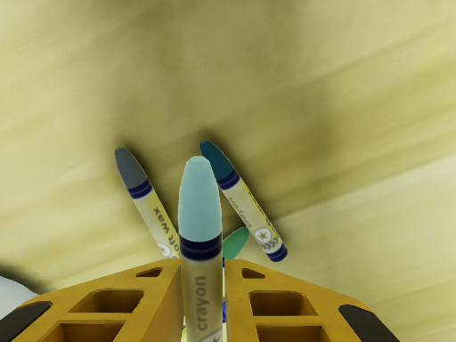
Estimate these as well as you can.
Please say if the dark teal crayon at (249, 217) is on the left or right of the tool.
Right
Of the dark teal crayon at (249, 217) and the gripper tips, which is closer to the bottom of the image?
The gripper tips
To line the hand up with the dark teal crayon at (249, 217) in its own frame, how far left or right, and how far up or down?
Right: 0.6 in, down: 0.8 in
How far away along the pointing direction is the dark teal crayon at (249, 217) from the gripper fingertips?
2.3 in
